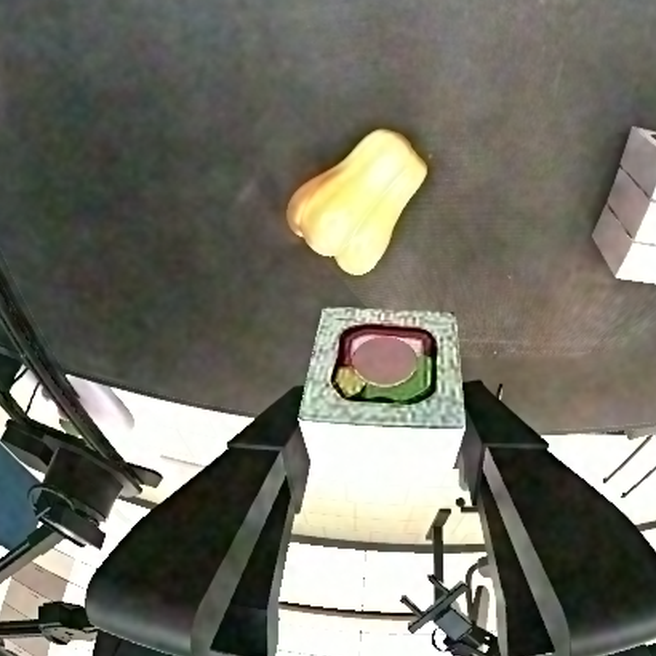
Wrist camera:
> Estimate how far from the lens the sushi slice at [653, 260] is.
The range from the camera to the sushi slice at [653, 260] is 15.8 centimetres.
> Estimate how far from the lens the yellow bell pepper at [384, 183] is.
The range from the camera to the yellow bell pepper at [384, 183] is 15.9 centimetres.
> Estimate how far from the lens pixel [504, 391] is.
The range from the camera to pixel [504, 391] is 29.9 centimetres.
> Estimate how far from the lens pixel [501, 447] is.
The range from the camera to pixel [501, 447] is 8.5 centimetres.
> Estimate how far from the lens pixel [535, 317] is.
The range from the camera to pixel [535, 317] is 24.3 centimetres.
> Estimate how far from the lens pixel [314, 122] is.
The range from the camera to pixel [314, 122] is 17.8 centimetres.
